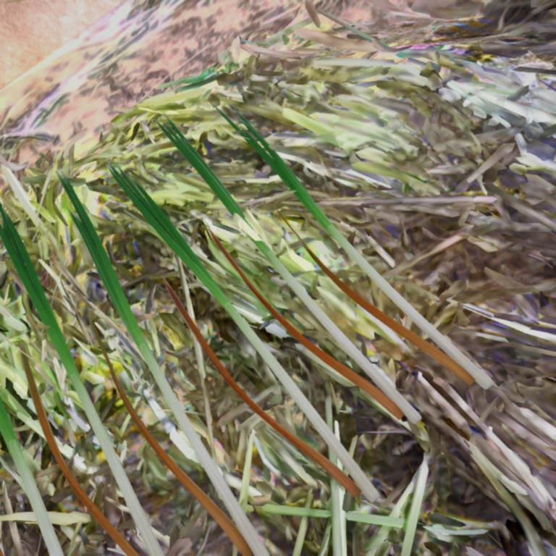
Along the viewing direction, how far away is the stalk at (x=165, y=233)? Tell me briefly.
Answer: From the viewpoint of this photo, the stalk at (x=165, y=233) is 20.6 inches away.
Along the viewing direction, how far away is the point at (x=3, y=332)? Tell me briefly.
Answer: From the viewpoint of this photo, the point at (x=3, y=332) is 20.3 inches away.
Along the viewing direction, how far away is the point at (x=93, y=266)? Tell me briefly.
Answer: From the viewpoint of this photo, the point at (x=93, y=266) is 22.5 inches away.
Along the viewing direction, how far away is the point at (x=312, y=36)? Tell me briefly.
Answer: From the viewpoint of this photo, the point at (x=312, y=36) is 29.3 inches away.
